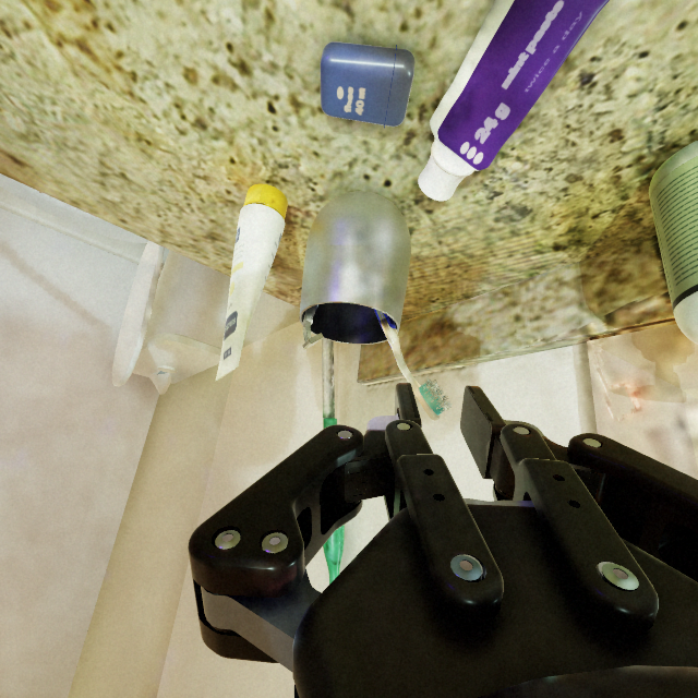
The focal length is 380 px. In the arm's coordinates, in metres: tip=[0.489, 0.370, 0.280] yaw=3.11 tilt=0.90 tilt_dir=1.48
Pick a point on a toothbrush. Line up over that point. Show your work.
Toothbrush: at (423, 396)
Spot straight below the gripper: (446, 113)
Error right in the picture ≈ 0.008 m, after correcting for the viewing angle (in raw pixels, the point is left of the landing spot)
Error up in the picture ≈ -0.094 m
Picture right, in the arm's axes = (cos(yaw), sin(yaw)) = (cos(3.11), sin(3.11)) = (-1.000, 0.032)
Picture up, in the arm's axes = (-sin(yaw), cos(yaw)) = (-0.032, -1.000)
Move = error right · picture right + error up · picture up = 0.008 · (-1.000, 0.032) + (-0.094) · (-0.032, -1.000) = (-0.005, 0.094) m
New position = tip + move = (0.489, 0.370) + (-0.005, 0.094) = (0.484, 0.464) m
Distance to move = √((-0.005)² + 0.094²) = 0.094 m
Lined up already (within 0.02 m)? 0.094 ≥ 0.02, so no
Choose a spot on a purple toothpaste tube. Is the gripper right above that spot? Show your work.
Purple toothpaste tube: at (483, 80)
Spot straight below the gripper: (446, 113)
Error right in the picture ≈ 0.016 m
Error up in the picture ≈ 0.022 m
Picture right, in the arm's axes = (cos(yaw), sin(yaw)) = (cos(3.11), sin(3.11)) = (-1.000, 0.032)
Picture up, in the arm's axes = (-sin(yaw), cos(yaw)) = (-0.032, -1.000)
Move = error right · picture right + error up · picture up = 0.016 · (-1.000, 0.032) + 0.022 · (-0.032, -1.000) = (-0.017, -0.021) m
New position = tip + move = (0.489, 0.370) + (-0.017, -0.021) = (0.472, 0.349) m
Distance to move = √((-0.017)² + (-0.021)²) = 0.027 m
Lined up (within 0.02 m)? 0.027 ≥ 0.02, so no
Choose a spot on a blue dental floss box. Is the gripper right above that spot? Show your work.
Blue dental floss box: at (371, 94)
Spot straight below the gripper: (446, 113)
Error right in the picture ≈ -0.046 m
Error up in the picture ≈ 0.016 m
Picture right, in the arm's axes = (cos(yaw), sin(yaw)) = (cos(3.11), sin(3.11)) = (-1.000, 0.032)
Picture up, in the arm's axes = (-sin(yaw), cos(yaw)) = (-0.032, -1.000)
Move = error right · picture right + error up · picture up = -0.046 · (-1.000, 0.032) + 0.016 · (-0.032, -1.000) = (0.045, -0.017) m
New position = tip + move = (0.489, 0.370) + (0.045, -0.017) = (0.534, 0.353) m
Distance to move = √(0.045² + (-0.017)²) = 0.048 m
Lined up (within 0.02 m)? 0.048 ≥ 0.02, so no
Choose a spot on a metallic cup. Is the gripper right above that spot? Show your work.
Metallic cup: at (378, 250)
Spot straight below the gripper: (446, 113)
Error right in the picture ≈ -0.033 m
Error up in the picture ≈ -0.064 m
Picture right, in the arm's axes = (cos(yaw), sin(yaw)) = (cos(3.11), sin(3.11)) = (-1.000, 0.032)
Picture up, in the arm's axes = (-sin(yaw), cos(yaw)) = (-0.032, -1.000)
Move = error right · picture right + error up · picture up = -0.033 · (-1.000, 0.032) + (-0.064) · (-0.032, -1.000) = (0.035, 0.063) m
New position = tip + move = (0.489, 0.370) + (0.035, 0.063) = (0.524, 0.433) m
Distance to move = √(0.035² + 0.063²) = 0.072 m
Lined up (within 0.02 m)? 0.072 ≥ 0.02, so no
